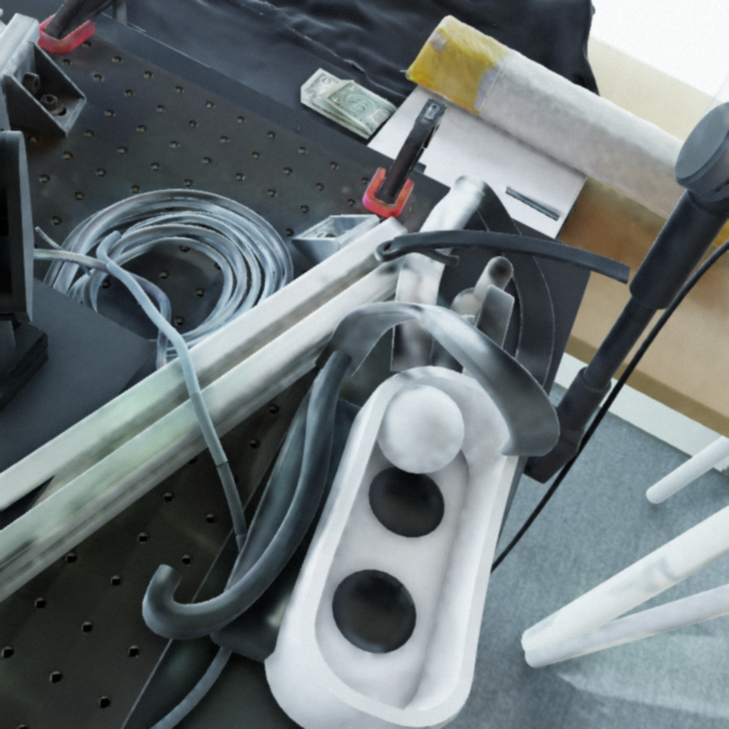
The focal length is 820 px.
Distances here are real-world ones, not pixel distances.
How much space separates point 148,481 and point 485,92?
0.565 metres

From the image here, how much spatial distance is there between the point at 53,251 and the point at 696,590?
1.325 m

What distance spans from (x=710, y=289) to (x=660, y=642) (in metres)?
0.782

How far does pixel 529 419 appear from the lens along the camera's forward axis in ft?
1.326

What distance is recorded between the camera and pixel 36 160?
1.761 feet

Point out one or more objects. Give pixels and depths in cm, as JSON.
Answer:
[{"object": "green banknotes", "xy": [345, 106], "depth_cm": 80.1}, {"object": "long roll", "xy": [511, 84], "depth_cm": 80.8}]

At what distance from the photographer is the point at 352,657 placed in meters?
0.399

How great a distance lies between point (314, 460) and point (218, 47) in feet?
1.824

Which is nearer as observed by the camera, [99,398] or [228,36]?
[99,398]

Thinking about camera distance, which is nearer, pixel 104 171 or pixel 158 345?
pixel 158 345

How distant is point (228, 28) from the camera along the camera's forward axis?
843mm

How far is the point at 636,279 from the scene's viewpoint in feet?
1.394

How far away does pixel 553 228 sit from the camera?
793 millimetres

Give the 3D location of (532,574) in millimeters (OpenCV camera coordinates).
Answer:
(284, 355, 1391)

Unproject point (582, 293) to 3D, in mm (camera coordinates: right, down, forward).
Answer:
(160, -52, 607)

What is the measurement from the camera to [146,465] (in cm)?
40.7

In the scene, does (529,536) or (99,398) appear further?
(529,536)

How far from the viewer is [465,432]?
466 millimetres
